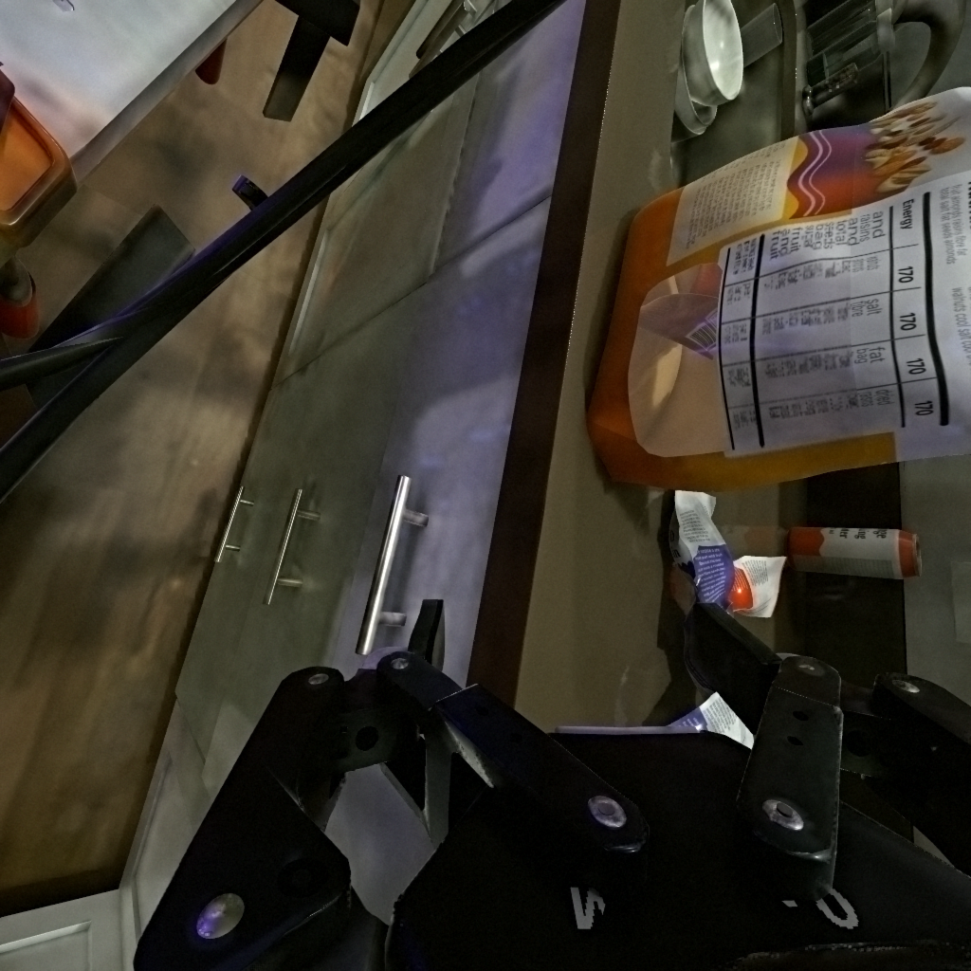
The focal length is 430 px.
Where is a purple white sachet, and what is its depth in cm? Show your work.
Location: (693, 550)
Opposite edges: (675, 562), (728, 547)
Size in pixels = sqrt((728 - 675)^2 + (562 - 547)^2) = 55 px
Physical size: about 4.2 cm
Depth = focal length * physical size / size in pixels = 430 * 4.2 / 55 = 32.8 cm
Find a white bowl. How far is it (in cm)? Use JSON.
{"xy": [720, 29], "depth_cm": 76.9}
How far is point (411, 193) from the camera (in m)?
0.619
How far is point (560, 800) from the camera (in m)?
0.062
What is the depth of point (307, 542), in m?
0.508
